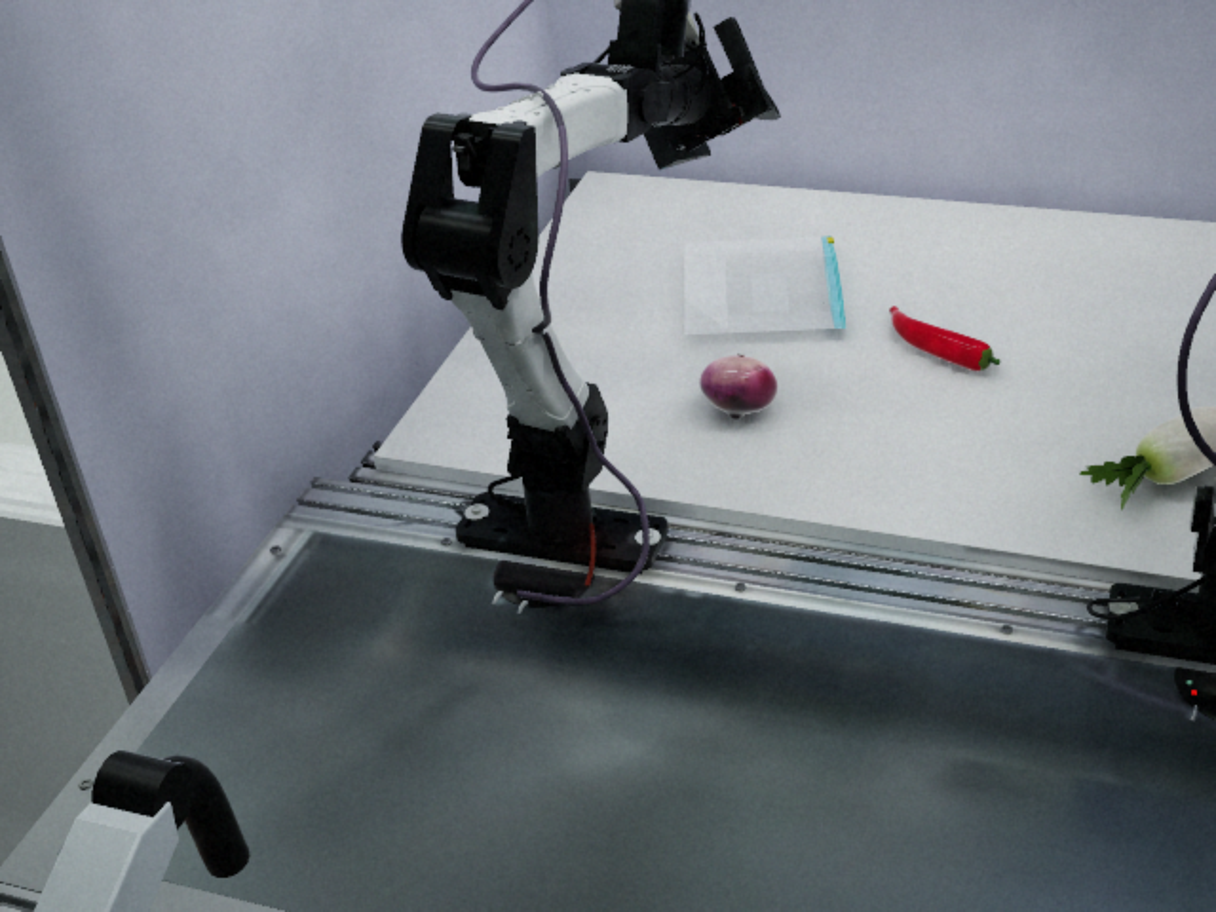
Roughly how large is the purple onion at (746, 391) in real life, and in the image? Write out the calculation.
True span ≈ 7.1 cm
Endpoints: (716, 361), (763, 408)
Span in pixels = √((763 − 716)² + (408 − 361)²) = 66 px
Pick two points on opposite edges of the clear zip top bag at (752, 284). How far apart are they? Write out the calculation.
True span ≈ 18.6 cm
Endpoints: (684, 288), (841, 281)
Span in pixels = √((841 − 684)² + (288 − 281)²) = 157 px
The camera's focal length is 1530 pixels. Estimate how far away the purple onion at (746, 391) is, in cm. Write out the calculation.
Depth = focal length × true span / span in pixels = 1530 × 7.1 / 66 = 164.6 cm
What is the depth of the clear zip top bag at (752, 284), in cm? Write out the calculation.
Depth = focal length × true span / span in pixels = 1530 × 18.6 / 157 = 181.3 cm
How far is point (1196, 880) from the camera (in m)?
1.110
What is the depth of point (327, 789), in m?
1.249
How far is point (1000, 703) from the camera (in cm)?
126.8
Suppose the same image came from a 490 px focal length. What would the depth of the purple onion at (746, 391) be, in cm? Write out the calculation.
Depth = focal length × true span / span in pixels = 490 × 7.1 / 66 = 52.7 cm
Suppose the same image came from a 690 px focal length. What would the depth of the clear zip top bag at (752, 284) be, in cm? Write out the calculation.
Depth = focal length × true span / span in pixels = 690 × 18.6 / 157 = 81.7 cm
